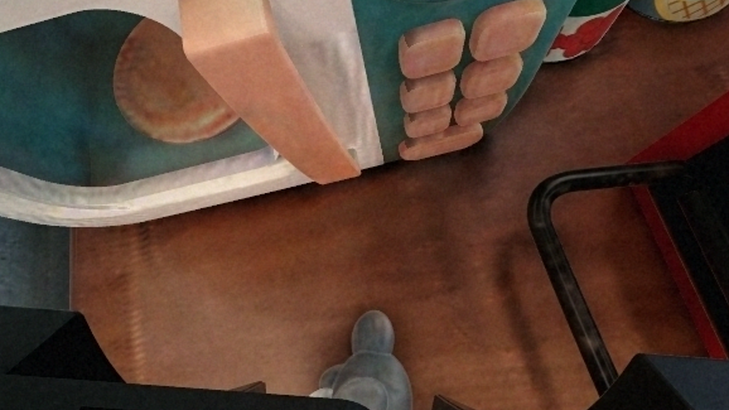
Estimate, in the real 3D scene, the distance from the spot at 501,363 to the spot at 178,321. Report lengths in cm. Roughly 15.6 centimeters in a straight line.
what's the real distance the spot at 537,133 to the spot at 642,290
Report lengths in cm. It comes to 8.6 centimeters.
Depth of the spot at 626,136 from the viewer (cm)? The depth is 19.0 centimeters.
Tell me the distance from the viewpoint to the spot at 642,290. Report lengths in cm. It's about 17.3 centimeters away.
Kindly provide the distance between the spot at 524,287 and the spot at 501,187. Report lengths in cm. My estimate is 4.8 centimeters.
